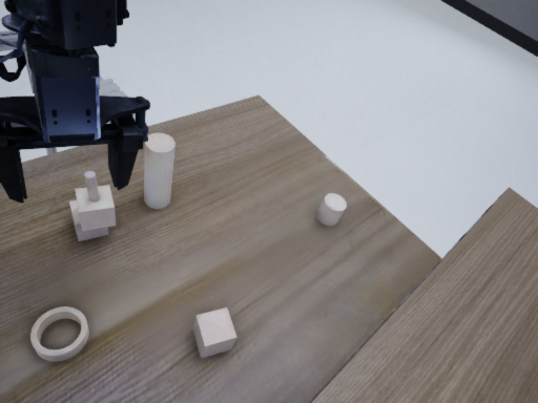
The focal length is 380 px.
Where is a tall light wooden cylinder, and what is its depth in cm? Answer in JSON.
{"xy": [157, 153], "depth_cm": 37.8}
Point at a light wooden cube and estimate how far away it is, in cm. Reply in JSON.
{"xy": [206, 331], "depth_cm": 33.4}
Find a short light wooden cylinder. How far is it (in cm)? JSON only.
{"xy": [327, 213], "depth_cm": 47.7}
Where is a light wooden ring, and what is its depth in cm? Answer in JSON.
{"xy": [81, 317], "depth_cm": 33.0}
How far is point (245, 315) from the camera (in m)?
0.385
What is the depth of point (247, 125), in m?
0.585
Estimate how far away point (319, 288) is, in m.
0.427
